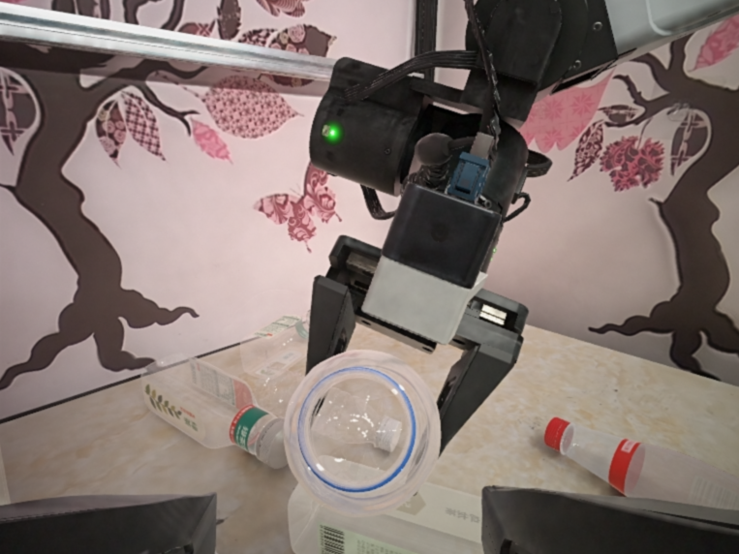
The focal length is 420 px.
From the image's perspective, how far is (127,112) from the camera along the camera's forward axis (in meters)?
0.542

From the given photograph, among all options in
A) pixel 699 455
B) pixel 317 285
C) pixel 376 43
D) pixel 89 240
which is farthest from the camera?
pixel 376 43

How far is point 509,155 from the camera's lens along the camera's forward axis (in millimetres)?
243

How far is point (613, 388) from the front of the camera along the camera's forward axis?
53.1 cm

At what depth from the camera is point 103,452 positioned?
42.0 cm

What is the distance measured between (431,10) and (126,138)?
61.1 centimetres

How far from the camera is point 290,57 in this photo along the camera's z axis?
2.059 ft

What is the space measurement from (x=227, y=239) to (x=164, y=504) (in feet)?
2.119

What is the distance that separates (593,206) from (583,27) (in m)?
0.555

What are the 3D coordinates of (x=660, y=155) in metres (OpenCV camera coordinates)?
(0.419, -0.175, 0.611)

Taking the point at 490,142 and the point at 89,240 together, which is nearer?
the point at 490,142

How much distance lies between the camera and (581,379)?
55.3 cm

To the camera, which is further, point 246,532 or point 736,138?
point 736,138

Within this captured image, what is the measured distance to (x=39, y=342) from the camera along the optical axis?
20.45 inches

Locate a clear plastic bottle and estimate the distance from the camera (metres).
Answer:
(350,444), 0.237 metres

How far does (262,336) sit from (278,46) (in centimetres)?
45.0

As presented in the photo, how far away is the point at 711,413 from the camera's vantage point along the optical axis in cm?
48.2

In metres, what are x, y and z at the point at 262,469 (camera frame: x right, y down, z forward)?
(-0.100, 0.181, 0.398)
